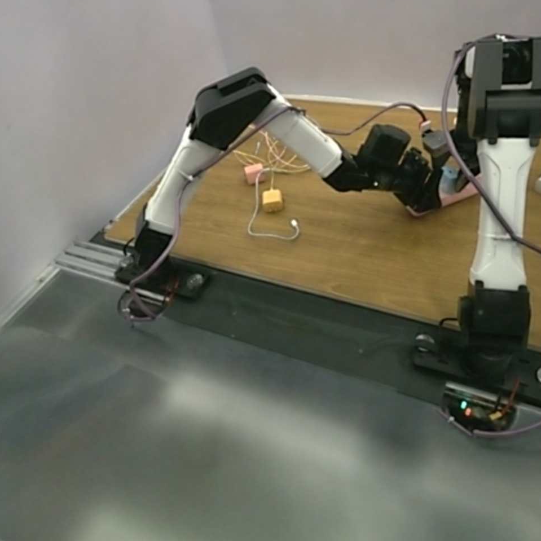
How far does the camera sit from pixel (504, 378)? [cm] -> ~62.3 cm
Judging from the image, how far is pixel (281, 150) from pixel (101, 159)? [cm] -> ~45.4 cm
When you look at this picture and think about how far things are from the camera, which would you say is nearer, pixel (305, 227) or pixel (173, 101)? -> Pixel (305, 227)
Quick check: how far is pixel (104, 413) from pixel (504, 378)? [cm] -> ~61.6 cm
If you measured from the camera, would pixel (104, 413) or pixel (101, 159) be closer? -> Pixel (104, 413)
How far does pixel (238, 176) lie from the point of view of this shot? [cm] -> ~110.7 cm
What's the range from the camera to pixel (281, 150)? [cm] -> ~115.5 cm
Compute the norm of the vector from pixel (173, 101) to pixel (238, 176). [cm] -> ~33.1 cm
